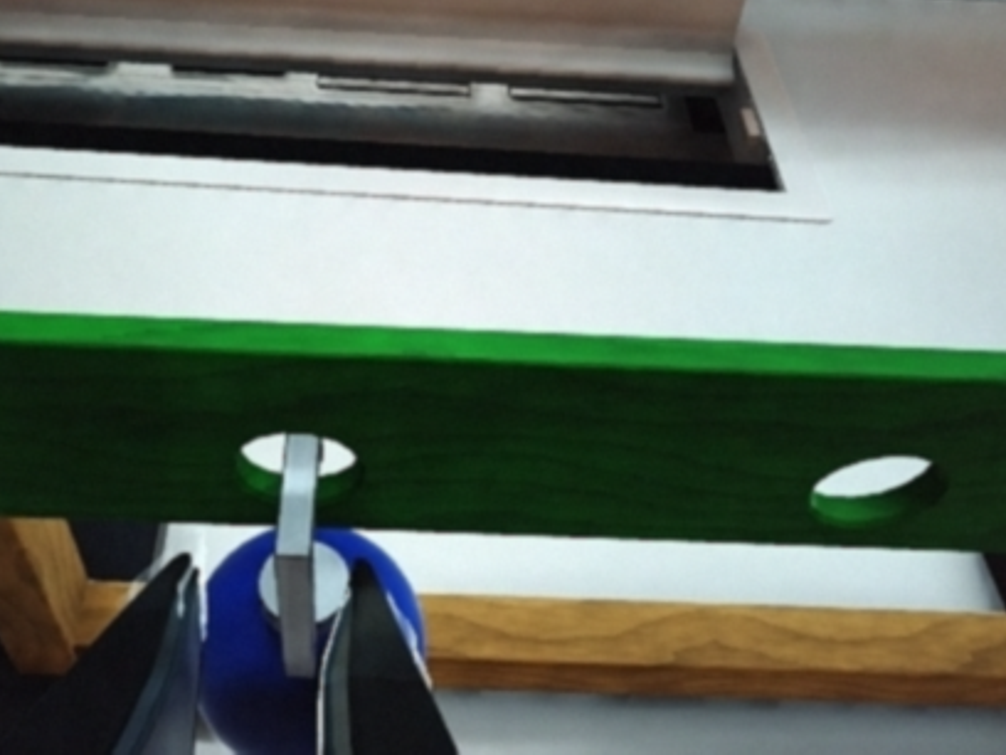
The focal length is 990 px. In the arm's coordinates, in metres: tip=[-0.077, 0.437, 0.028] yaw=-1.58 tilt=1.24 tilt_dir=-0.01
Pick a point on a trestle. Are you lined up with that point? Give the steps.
Trestle: at (590, 650)
Spot straight below the gripper: (276, 689)
Offset right in the image ~ 0.059 m
Offset up in the image ~ 0.039 m
Image right, in the arm's axes = (cos(yaw), sin(yaw)) = (cos(-1.58), sin(-1.58)) = (-0.009, -1.000)
Image up, in the arm's axes = (-sin(yaw), cos(yaw)) = (1.000, -0.009)
Move = offset right * image right + offset up * image up = 0.059 * (-0.009, -1.000) + 0.039 * (1.000, -0.009) = (0.038, -0.059) m
Target = tip + move = (-0.077, 0.437) + (0.038, -0.059) = (-0.039, 0.378) m
Length of the move = sqrt(0.038**2 + (-0.059)**2) = 0.070 m
Lined up (within 0.02 m)? 0.070 >= 0.02, so no
